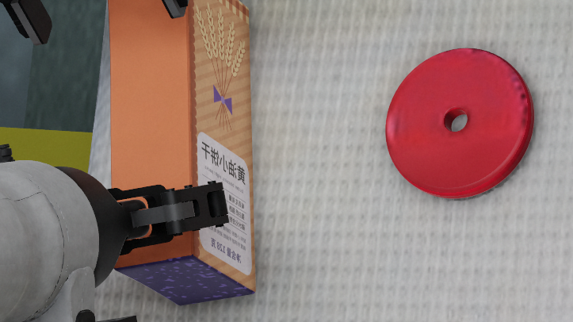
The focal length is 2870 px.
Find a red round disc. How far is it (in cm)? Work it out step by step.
Pixel: (443, 166)
Endpoints: (404, 178), (515, 68)
Span in the image = √((515 − 404)² + (178 − 68)²) = 156 px
Physical span ≈ 9.5 cm
Distance from the camera = focal length × physical span ÷ span in the image = 2870 × 9.5 ÷ 156 = 174.8 cm
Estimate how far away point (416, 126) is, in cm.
176.4
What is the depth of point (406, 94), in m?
1.773
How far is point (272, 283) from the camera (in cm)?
179.2
